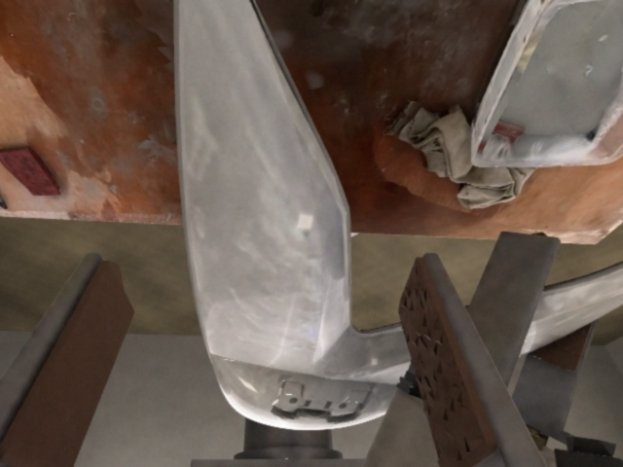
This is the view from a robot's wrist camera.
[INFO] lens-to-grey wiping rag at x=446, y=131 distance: 41 cm
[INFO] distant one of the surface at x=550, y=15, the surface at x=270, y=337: the surface at x=550, y=15
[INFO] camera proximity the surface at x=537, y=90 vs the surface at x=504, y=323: the surface at x=504, y=323
